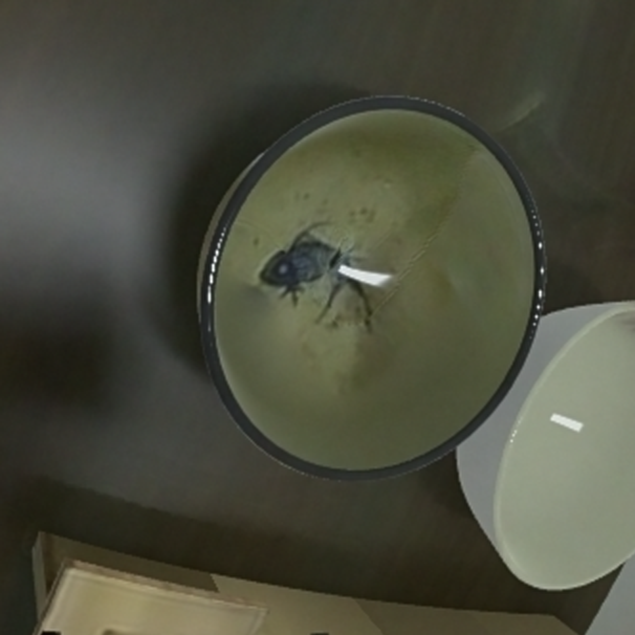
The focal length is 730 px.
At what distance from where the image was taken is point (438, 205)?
0.25 m

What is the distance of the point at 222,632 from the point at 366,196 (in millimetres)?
150

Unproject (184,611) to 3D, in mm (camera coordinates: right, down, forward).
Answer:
(-37, 91, 208)

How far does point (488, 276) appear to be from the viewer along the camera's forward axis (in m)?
0.25

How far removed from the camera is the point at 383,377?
256mm

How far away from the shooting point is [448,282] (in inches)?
10.11

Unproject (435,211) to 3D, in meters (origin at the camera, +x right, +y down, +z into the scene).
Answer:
(0.041, -0.036, 0.249)

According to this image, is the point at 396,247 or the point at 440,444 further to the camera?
the point at 396,247

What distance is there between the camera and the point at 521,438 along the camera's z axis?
305 millimetres

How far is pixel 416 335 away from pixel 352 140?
0.244 ft

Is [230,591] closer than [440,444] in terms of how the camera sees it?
No

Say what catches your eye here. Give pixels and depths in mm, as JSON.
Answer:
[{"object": "olive green bowl", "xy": [308, 291], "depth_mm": 250}]

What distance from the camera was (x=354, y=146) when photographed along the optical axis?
0.754ft

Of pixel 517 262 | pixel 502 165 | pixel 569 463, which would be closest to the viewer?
pixel 502 165

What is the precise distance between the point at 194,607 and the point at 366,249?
0.13 meters

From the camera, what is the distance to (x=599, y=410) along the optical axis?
0.31m

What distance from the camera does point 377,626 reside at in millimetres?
279

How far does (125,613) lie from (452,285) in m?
0.15
